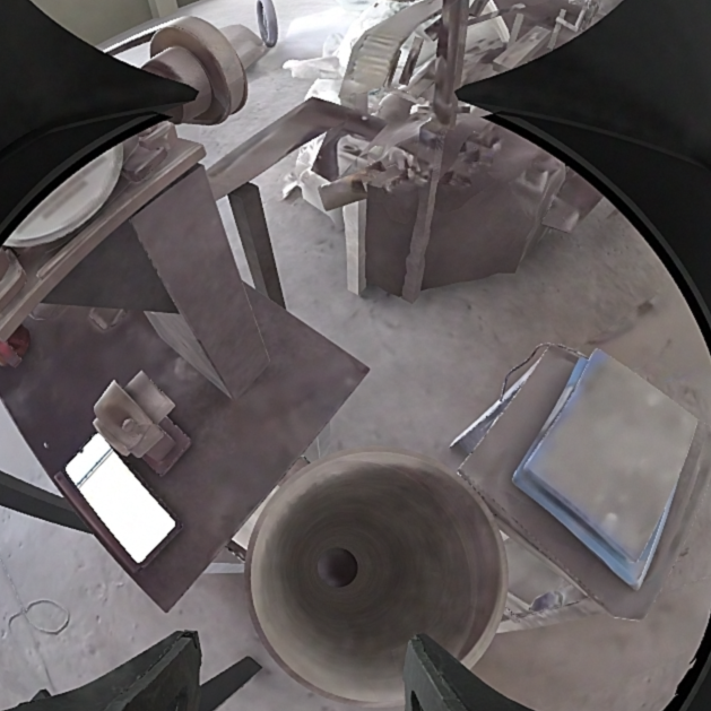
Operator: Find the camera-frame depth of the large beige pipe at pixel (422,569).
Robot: about 289 mm
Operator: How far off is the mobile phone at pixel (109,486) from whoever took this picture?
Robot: about 416 mm
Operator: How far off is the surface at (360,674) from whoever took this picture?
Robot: about 161 mm
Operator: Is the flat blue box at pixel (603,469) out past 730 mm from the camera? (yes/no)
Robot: no
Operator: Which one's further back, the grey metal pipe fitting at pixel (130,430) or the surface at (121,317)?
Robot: the surface at (121,317)
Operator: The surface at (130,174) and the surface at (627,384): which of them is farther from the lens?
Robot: the surface at (627,384)
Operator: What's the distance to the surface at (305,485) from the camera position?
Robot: about 187 mm
